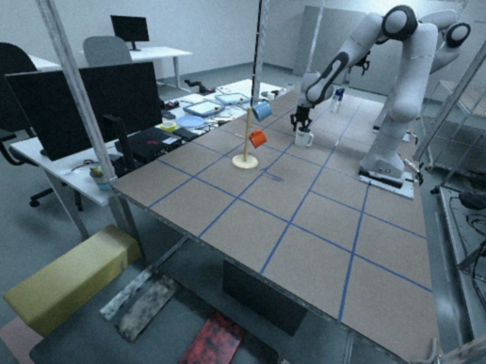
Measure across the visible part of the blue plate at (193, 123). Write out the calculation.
Actual span ≈ 20.0 cm
Edges: (176, 121), (204, 121)
Apparent span = 204 − 176 = 28 px
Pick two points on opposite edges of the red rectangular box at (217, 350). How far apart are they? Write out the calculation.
Actual span ≈ 15.5 cm
Edges: (196, 336), (231, 360)
Apparent span = √((231 − 196)² + (360 − 336)²) = 42 px
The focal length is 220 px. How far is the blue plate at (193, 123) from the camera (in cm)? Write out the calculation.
Depth = focal length × actual span ÷ apparent span = 220 × 20.0 ÷ 28 = 157.1 cm
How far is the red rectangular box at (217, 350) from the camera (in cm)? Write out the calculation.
Depth = focal length × actual span ÷ apparent span = 220 × 15.5 ÷ 42 = 81.2 cm
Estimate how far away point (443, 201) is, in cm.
222.8
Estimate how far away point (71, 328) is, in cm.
81.9
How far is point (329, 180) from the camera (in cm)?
108.7
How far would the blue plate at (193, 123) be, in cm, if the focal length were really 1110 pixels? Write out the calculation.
Depth = focal length × actual span ÷ apparent span = 1110 × 20.0 ÷ 28 = 792.9 cm
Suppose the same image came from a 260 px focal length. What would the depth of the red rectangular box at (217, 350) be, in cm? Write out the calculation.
Depth = focal length × actual span ÷ apparent span = 260 × 15.5 ÷ 42 = 96.0 cm
